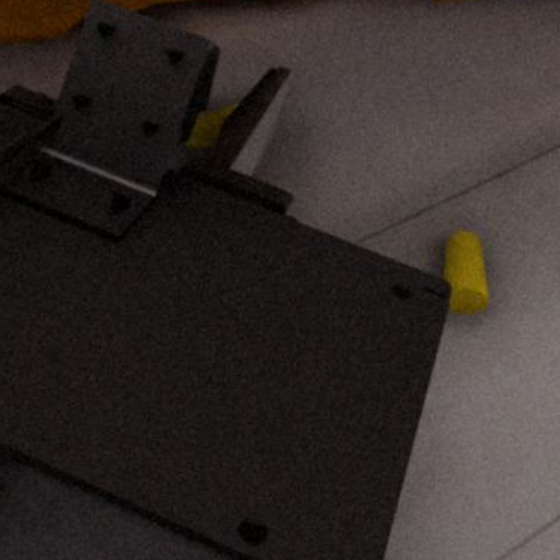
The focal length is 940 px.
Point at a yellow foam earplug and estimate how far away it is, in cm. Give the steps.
Position in the image: (472, 274)
Edges: (458, 231), (469, 313)
Size in pixels = √((469 - 458)² + (313 - 231)²) = 83 px
Real size ≈ 2.4 cm
Depth = focal length × real size / size in pixels = 940 × 2.4 / 83 = 27.2 cm
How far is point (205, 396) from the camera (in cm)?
15.5
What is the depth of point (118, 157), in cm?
19.7
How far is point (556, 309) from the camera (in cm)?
27.4
